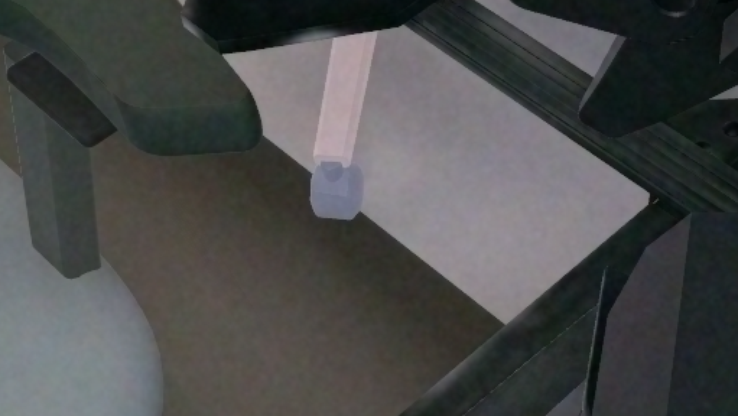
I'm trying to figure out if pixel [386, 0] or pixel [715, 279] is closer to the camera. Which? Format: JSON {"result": "pixel [715, 279]"}
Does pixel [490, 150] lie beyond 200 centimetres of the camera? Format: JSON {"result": false}
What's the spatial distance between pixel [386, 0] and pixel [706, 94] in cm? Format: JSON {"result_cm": 36.0}
